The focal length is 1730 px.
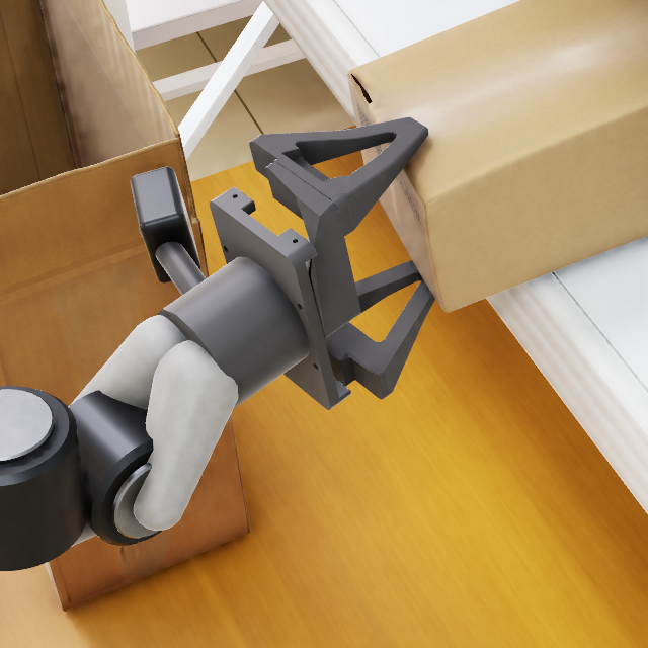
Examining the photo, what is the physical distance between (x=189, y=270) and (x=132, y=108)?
0.701 ft

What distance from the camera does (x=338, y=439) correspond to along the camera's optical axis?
118.5 centimetres

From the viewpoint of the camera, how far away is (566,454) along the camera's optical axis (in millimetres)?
1161

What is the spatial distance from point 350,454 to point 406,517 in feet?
0.223

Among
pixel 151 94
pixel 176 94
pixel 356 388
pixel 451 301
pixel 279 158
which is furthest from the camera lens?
pixel 176 94

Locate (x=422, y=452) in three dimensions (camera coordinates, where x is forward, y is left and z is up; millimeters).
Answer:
(1172, -67, -87)

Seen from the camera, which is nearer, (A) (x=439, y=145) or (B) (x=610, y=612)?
(A) (x=439, y=145)

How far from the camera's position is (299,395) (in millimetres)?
1218

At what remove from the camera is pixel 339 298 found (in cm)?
78.5

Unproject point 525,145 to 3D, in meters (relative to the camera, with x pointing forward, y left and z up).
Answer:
(0.791, -0.092, 0.082)

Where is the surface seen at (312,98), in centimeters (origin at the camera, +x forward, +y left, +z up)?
(238.3, 1.6, 31.1)

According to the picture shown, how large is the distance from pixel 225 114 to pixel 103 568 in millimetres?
1357

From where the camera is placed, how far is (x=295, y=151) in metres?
0.785

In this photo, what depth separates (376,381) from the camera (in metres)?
0.837

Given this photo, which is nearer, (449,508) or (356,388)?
(449,508)

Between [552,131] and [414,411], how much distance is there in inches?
17.06

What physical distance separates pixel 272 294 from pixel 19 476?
14.4cm

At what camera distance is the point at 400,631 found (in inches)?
42.04

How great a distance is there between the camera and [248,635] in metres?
1.074

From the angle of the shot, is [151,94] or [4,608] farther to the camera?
[4,608]

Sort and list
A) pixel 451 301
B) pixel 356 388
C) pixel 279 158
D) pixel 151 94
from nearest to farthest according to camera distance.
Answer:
pixel 279 158 < pixel 451 301 < pixel 151 94 < pixel 356 388

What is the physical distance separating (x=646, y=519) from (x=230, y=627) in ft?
0.907

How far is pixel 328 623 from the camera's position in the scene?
1076mm
